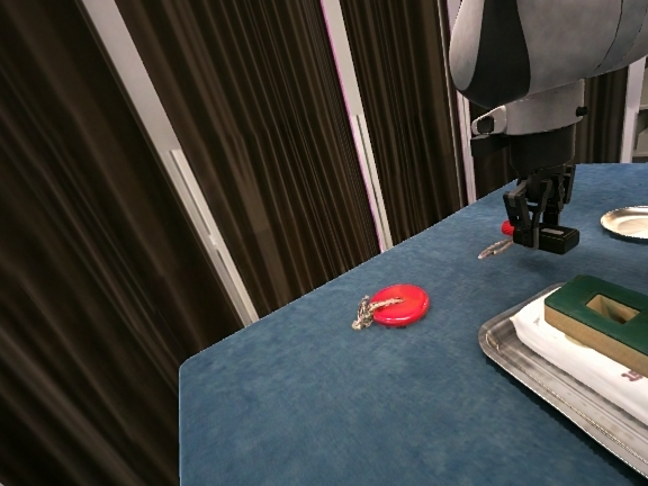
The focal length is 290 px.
So how far away from us is the metal plate seen at column 631, row 221 in this picture?
[a] 70 centimetres [b] 45 centimetres
b
Measure how far the spot at pixel column 531, row 171 and the metal plate seen at column 631, row 221 are from each other.
[a] 32 centimetres [b] 183 centimetres [c] 57 centimetres [d] 102 centimetres
a
Check: the spot at pixel column 566, row 122 nearer than 70 centimetres to camera?
[a] Yes [b] No
a
Quick one: the spot at pixel column 190, row 471 nearer the lens than the spot at pixel column 540, row 245?
[a] No [b] Yes
b
i need the depth for the spot at pixel column 531, row 171
[a] 71 centimetres [b] 146 centimetres [c] 34 centimetres
c
what depth is the spot at pixel column 200, row 479 at
[a] 19 centimetres [b] 31 centimetres [c] 52 centimetres
b
